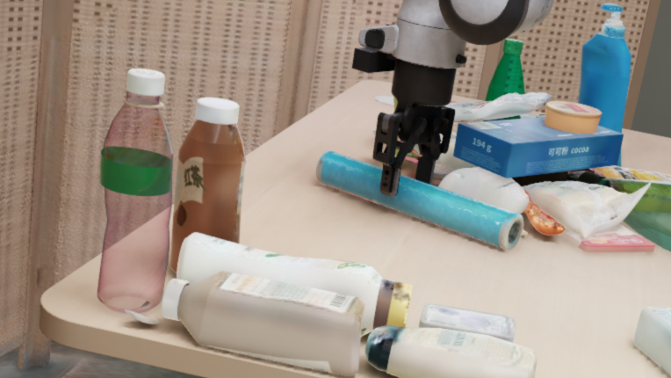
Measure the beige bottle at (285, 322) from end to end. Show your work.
Actual size ~ 15.9 cm
Endpoints: (179, 300), (360, 338)
Size in the image = sqrt((360 - 179)**2 + (338 - 300)**2) = 185 px
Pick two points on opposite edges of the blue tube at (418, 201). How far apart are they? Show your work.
Actual size ~ 4.5 cm
Endpoints: (413, 216), (425, 183)
Size in the image = sqrt((425 - 413)**2 + (216 - 183)**2) = 35 px
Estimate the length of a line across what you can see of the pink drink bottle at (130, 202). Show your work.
Actual size ~ 5.5 cm
Endpoints: (105, 202), (172, 203)
Size in the image = sqrt((172 - 105)**2 + (203 - 202)**2) = 67 px
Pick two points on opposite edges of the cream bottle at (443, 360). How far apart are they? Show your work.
Actual size ~ 12.1 cm
Endpoints: (390, 352), (534, 376)
Size in the image = sqrt((534 - 390)**2 + (376 - 352)**2) = 146 px
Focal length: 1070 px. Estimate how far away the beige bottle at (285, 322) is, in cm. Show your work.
Distance from the camera = focal length * actual size / size in the image = 1070 * 15.9 / 185 = 92.0 cm
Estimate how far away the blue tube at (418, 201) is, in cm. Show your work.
Distance from the camera = focal length * actual size / size in the image = 1070 * 4.5 / 35 = 137.6 cm
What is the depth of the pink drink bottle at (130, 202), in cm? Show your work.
Distance from the camera = focal length * actual size / size in the image = 1070 * 5.5 / 67 = 87.8 cm
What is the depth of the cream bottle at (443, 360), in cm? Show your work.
Distance from the camera = focal length * actual size / size in the image = 1070 * 12.1 / 146 = 88.7 cm
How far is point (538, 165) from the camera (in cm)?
141.6
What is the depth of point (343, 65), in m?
2.34
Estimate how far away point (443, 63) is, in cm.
127.5
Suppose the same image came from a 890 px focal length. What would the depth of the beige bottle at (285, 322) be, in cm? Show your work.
Distance from the camera = focal length * actual size / size in the image = 890 * 15.9 / 185 = 76.5 cm
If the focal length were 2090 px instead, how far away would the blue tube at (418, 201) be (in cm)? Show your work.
Distance from the camera = focal length * actual size / size in the image = 2090 * 4.5 / 35 = 268.7 cm
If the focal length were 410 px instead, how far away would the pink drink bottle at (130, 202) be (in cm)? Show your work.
Distance from the camera = focal length * actual size / size in the image = 410 * 5.5 / 67 = 33.7 cm
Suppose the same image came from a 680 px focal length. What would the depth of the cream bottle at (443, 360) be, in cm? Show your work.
Distance from the camera = focal length * actual size / size in the image = 680 * 12.1 / 146 = 56.4 cm
